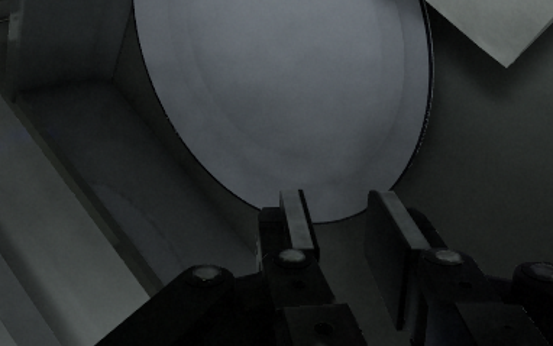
When point [107, 171] and point [437, 174] are compared by distance to the camera, the closer is point [437, 174].
The estimated depth of point [62, 9] from the camera is 35.5 centimeters.
The camera depth at point [31, 68] is 38.3 centimeters.
The distance between the lens and point [201, 220] is 39.6 centimeters.
